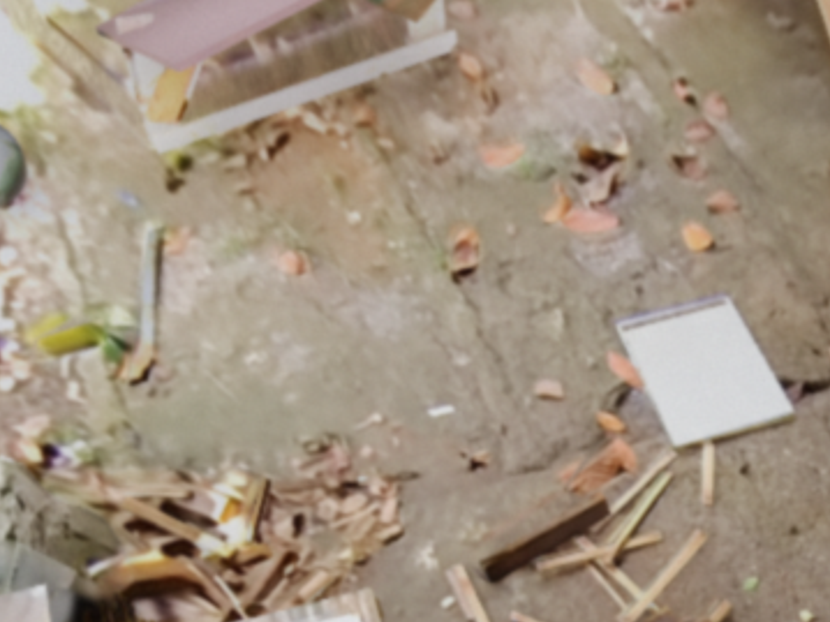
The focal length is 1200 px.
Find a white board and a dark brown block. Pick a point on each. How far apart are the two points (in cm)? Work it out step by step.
White board: at (717, 368), depth: about 279.8 cm
Dark brown block: at (544, 539), depth: about 260.0 cm
Difference across the image: about 57.6 cm
Depth difference = 279.8 - 260.0 = 19.8 cm
Straight-line distance = sqrt(difference across the image^2 + depth difference^2) = sqrt(57.6^2 + 19.8^2) = 60.9 cm
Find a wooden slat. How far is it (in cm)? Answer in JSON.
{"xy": [627, 620], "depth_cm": 248.8}
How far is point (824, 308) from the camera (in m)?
2.868
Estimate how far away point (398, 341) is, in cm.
309.6
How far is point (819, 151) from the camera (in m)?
3.153
